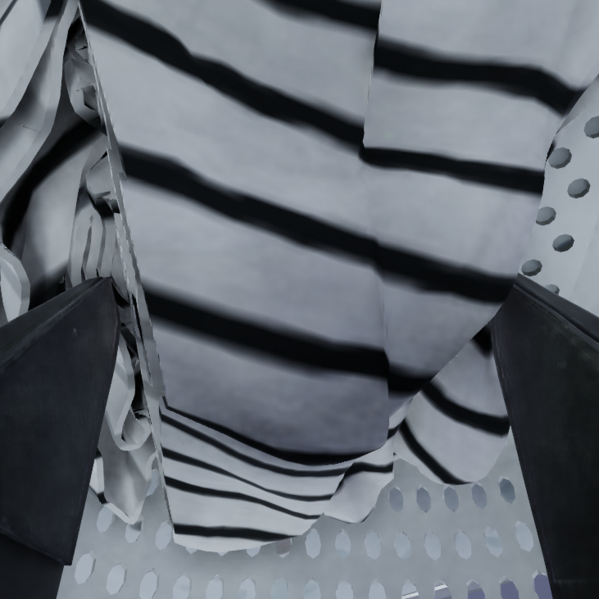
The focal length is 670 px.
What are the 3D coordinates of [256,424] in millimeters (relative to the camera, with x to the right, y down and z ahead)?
(-7, 21, 112)

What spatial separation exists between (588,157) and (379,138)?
0.291 feet

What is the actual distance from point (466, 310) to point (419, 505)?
171 millimetres

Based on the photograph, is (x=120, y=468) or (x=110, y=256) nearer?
(x=110, y=256)

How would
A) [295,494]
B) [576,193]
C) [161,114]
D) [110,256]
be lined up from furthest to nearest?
[576,193] > [295,494] > [110,256] > [161,114]

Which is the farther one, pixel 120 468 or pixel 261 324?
pixel 120 468

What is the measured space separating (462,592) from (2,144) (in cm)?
18.5

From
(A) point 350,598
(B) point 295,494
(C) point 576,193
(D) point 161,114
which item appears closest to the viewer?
(D) point 161,114

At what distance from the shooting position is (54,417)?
11.7cm

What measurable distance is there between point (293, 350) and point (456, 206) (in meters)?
0.038

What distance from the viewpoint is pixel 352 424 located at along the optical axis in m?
0.122

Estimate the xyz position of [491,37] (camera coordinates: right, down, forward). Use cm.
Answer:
(2.9, -4.0, 10.3)

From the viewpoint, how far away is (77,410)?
12.8 centimetres

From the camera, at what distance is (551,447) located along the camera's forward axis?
11.7 centimetres

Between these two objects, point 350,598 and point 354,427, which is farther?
point 350,598

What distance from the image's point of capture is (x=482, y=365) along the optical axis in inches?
6.21

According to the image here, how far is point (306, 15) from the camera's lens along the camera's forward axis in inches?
3.77

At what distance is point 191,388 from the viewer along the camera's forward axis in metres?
0.110

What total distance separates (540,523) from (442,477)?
2.16 inches

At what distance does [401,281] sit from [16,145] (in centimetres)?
7.4

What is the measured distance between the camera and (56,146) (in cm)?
13.6

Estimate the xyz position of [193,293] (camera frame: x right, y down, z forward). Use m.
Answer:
(-0.017, -0.001, 0.108)

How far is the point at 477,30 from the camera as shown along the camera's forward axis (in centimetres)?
10.1
